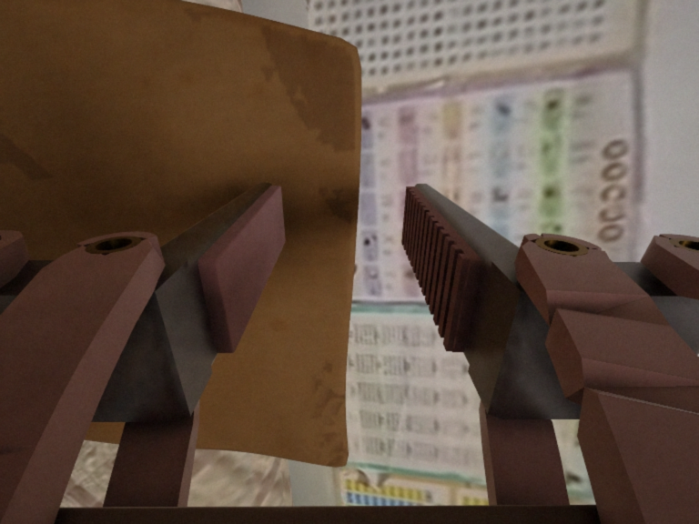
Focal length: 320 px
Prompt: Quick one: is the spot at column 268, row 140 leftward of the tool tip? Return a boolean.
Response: true

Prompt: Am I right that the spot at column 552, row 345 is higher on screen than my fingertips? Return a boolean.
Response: false

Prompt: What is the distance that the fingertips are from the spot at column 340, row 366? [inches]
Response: 3.3 in

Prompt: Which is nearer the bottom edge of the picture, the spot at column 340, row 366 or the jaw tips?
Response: the spot at column 340, row 366

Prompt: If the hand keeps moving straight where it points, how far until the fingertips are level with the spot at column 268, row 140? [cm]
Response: 2.1 cm

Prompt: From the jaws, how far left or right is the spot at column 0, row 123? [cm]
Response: 12.8 cm left

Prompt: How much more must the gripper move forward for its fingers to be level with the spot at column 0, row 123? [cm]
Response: 2.9 cm

